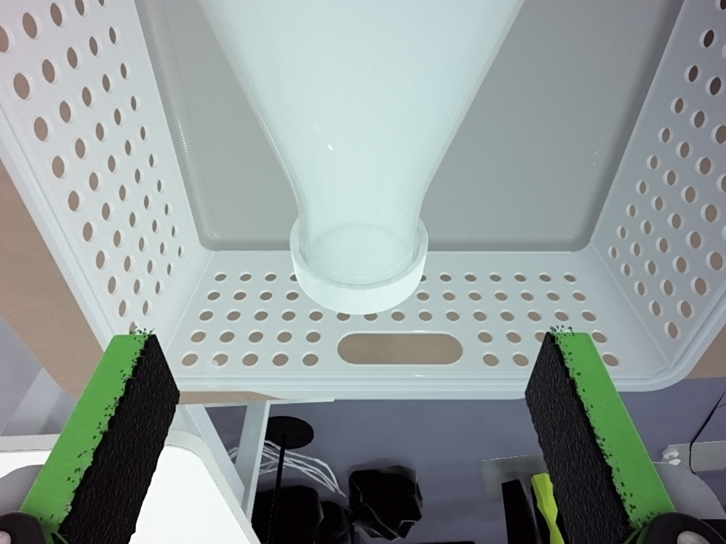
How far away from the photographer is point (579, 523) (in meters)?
0.089

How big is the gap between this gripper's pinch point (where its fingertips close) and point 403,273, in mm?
60

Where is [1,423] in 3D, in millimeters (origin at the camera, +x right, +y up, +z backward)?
(-758, -318, -1004)

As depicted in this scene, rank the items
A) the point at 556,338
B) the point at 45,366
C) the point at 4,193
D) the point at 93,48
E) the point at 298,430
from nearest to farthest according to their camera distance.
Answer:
the point at 556,338, the point at 93,48, the point at 4,193, the point at 45,366, the point at 298,430

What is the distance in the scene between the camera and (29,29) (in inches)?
6.73

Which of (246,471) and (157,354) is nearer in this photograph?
(157,354)

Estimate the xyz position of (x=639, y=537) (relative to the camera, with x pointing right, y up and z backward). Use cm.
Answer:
(4.2, -4.1, -7.4)

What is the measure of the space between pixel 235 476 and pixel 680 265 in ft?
4.630

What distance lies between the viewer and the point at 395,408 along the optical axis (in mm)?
1844

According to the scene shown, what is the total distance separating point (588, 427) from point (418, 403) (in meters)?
1.808

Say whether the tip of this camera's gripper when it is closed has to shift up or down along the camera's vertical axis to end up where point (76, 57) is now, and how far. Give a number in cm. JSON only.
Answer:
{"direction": "up", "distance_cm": 9.3}

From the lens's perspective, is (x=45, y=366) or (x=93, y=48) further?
(x=45, y=366)

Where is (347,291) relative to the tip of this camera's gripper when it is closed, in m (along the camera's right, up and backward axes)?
(-0.003, 0.006, -0.052)

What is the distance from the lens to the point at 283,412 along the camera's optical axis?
6.103 ft

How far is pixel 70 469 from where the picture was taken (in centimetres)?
8.1

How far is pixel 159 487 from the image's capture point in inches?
19.56

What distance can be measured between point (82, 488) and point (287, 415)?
6.192 feet

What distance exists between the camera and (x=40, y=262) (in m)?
0.241

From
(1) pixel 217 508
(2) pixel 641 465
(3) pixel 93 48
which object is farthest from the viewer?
(1) pixel 217 508

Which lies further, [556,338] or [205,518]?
[205,518]

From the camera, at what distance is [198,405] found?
1.165 m

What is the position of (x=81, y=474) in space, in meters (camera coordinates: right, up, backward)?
(-0.047, -0.034, -0.080)

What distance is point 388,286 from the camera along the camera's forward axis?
0.572ft

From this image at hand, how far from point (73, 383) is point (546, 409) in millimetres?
305

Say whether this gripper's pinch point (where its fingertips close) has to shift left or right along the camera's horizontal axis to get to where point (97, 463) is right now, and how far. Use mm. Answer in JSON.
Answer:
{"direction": "left", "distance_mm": 43}

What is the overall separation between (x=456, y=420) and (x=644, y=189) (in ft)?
5.952

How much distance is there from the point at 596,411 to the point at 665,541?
0.023 metres
